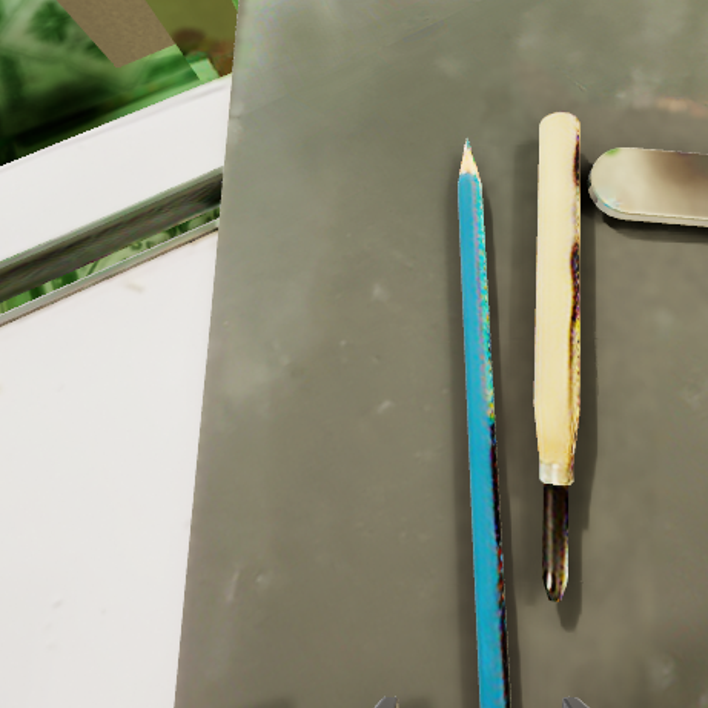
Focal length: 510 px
Relative to the camera, the chisel at (558, 278) sits at a depth of 13cm.
In this image, the depth of the blue pencil at (484, 506) is roughly 13cm.
The grey flat bar at (691, 195) has a depth from the camera of 14cm.
Measured in 3D, the distance from the surface at (612, 616) to the grey flat bar at (691, 195) is 12cm.
